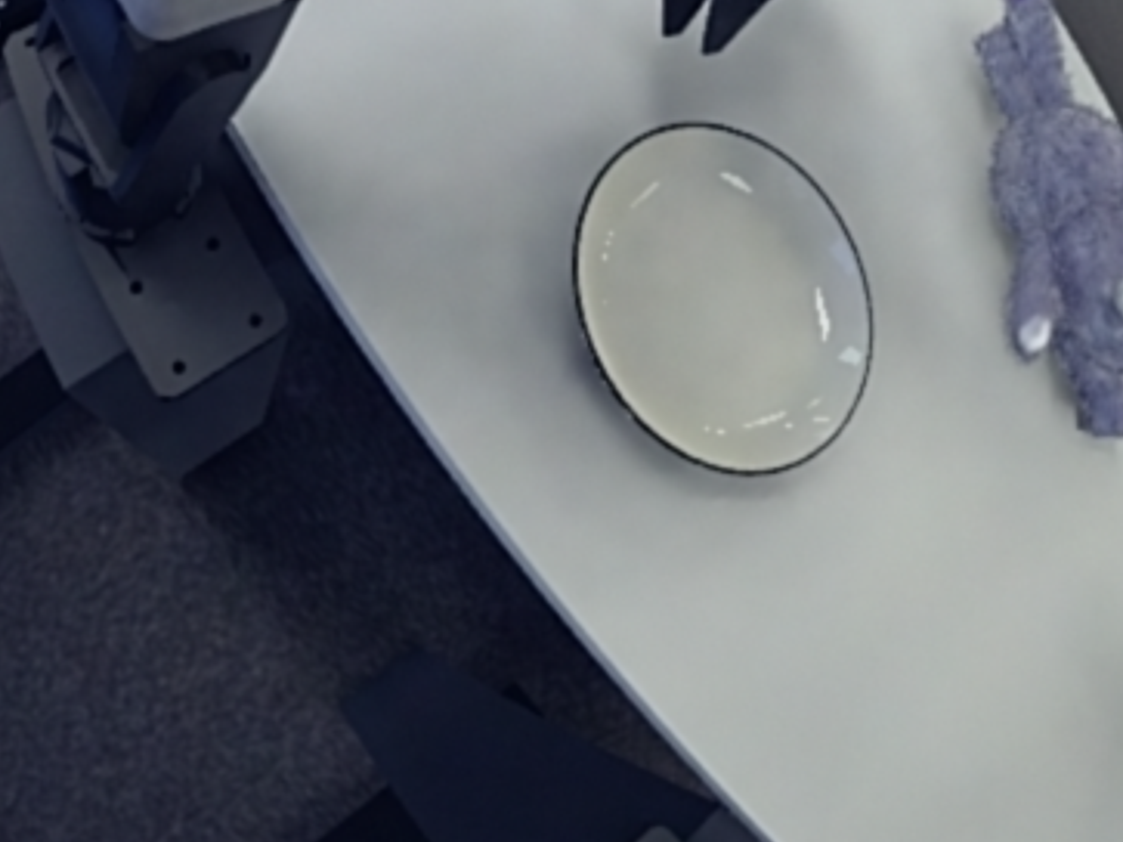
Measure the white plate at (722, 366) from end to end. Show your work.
Physical size ≈ 18.1 cm
Endpoints: (641, 136), (804, 462)
Apparent size = √((804 − 641)² + (462 − 136)²) = 364 px
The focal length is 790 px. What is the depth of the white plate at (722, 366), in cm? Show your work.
Depth = focal length × physical size / apparent size = 790 × 18.1 / 364 = 39.3 cm
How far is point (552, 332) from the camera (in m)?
0.365
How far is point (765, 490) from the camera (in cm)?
41.0
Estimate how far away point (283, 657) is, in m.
0.877
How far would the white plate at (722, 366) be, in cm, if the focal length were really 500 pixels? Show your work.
Depth = focal length × physical size / apparent size = 500 × 18.1 / 364 = 24.9 cm
